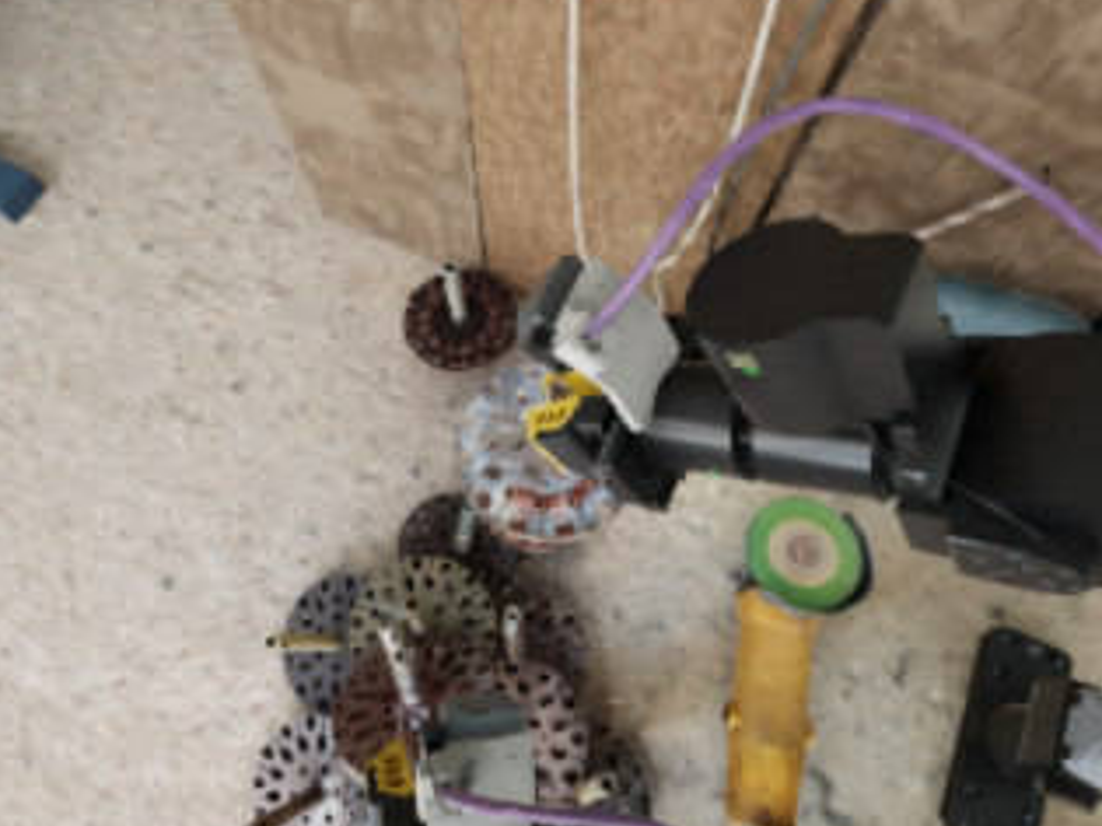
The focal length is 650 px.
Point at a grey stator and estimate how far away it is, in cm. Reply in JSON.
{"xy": [547, 495], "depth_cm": 46.8}
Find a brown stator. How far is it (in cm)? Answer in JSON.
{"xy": [509, 621], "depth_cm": 55.5}
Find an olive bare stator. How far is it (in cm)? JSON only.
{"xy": [428, 600], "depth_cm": 62.5}
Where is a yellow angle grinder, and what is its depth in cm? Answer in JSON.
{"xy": [767, 771], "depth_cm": 56.5}
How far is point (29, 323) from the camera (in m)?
0.86
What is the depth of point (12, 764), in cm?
66.0
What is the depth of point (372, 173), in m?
0.74
